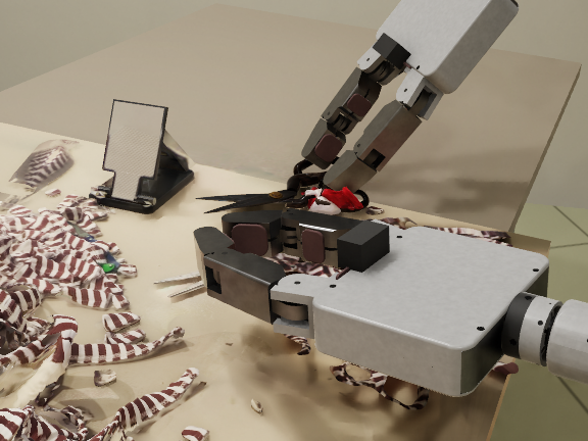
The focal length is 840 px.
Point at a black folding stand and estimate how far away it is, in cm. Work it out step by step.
Position in the image: (132, 130)
Edges: (135, 212), (162, 106)
Size in pixels = sqrt((162 - 135)^2 + (212 - 106)^2) = 109 px
Real size: about 12.1 cm
Distance from the camera = focal length * real size / size in pixels = 840 * 12.1 / 109 = 93.2 cm
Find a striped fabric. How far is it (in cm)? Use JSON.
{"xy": [47, 160], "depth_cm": 103.2}
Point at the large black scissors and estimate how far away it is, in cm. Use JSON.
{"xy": [331, 206], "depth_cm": 96.7}
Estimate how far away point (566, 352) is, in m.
0.557
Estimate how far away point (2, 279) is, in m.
0.789
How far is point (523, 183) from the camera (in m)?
1.099
